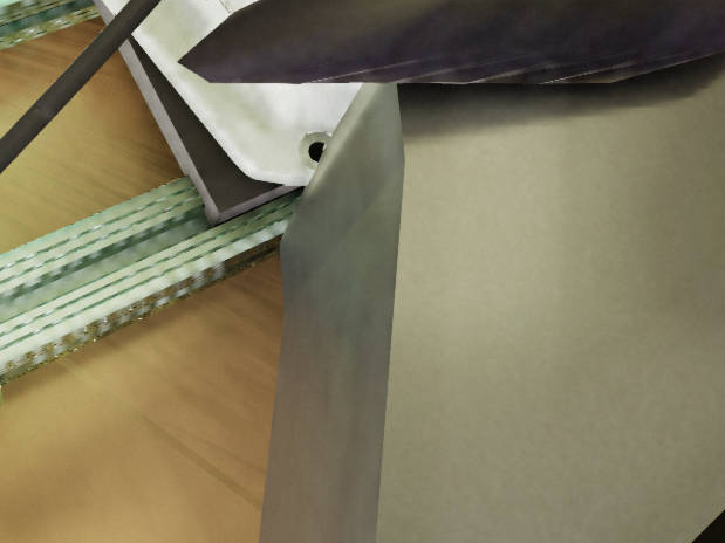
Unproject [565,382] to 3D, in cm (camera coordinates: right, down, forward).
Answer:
(5.1, 2.8, 29.1)

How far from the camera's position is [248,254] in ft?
1.498

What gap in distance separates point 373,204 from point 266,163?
0.399ft

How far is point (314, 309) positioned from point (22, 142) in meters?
0.138

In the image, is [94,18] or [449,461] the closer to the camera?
[449,461]

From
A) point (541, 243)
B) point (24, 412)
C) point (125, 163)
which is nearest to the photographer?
point (541, 243)

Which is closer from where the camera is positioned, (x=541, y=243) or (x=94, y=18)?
(x=541, y=243)

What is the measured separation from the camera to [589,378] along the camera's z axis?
0.293 m

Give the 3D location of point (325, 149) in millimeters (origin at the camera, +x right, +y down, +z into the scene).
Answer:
(-14, -47, 447)

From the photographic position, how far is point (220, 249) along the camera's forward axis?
0.447 meters

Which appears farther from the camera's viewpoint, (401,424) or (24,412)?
(24,412)

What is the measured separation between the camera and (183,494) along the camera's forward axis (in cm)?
45.4

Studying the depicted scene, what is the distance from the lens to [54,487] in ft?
1.454

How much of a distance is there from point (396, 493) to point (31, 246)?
0.693ft

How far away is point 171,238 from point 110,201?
1.53 inches

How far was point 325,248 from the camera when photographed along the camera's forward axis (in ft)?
1.251

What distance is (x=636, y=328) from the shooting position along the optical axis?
11.84 inches

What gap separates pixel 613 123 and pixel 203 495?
0.229 metres

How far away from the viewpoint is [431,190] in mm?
297

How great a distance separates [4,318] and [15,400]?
35 mm

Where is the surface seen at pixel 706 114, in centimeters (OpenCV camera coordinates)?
(9.9, -4.5, 32.6)

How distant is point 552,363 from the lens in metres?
0.292

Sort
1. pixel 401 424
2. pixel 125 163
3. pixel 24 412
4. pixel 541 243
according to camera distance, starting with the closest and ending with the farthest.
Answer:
pixel 401 424, pixel 541 243, pixel 24 412, pixel 125 163
